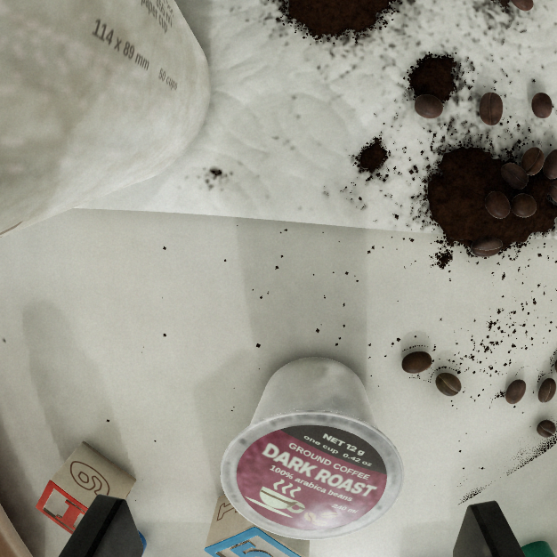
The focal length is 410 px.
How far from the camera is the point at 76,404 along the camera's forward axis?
159 millimetres

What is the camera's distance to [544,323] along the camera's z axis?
0.131 meters

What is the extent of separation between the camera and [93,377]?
6.06 inches

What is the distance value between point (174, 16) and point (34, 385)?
163 millimetres

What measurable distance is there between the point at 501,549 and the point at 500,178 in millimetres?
104

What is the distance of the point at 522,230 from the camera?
11.7 centimetres

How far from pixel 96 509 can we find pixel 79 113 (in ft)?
0.268

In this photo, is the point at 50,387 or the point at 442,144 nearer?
the point at 442,144

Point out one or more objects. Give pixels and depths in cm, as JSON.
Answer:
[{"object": "coffee pod", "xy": [307, 489], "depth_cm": 10.1}]

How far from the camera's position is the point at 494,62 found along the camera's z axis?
107mm

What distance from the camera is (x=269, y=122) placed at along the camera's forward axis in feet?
0.395

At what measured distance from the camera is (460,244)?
0.126 meters

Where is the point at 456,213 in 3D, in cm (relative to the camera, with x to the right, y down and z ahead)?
(5.6, -2.0, 11.8)

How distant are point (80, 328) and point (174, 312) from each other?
4.3cm

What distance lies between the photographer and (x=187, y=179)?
5.00 inches

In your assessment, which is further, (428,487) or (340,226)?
(428,487)

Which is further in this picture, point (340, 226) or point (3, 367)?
point (3, 367)

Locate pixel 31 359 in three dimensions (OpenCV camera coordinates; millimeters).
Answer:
(-108, 38, 156)
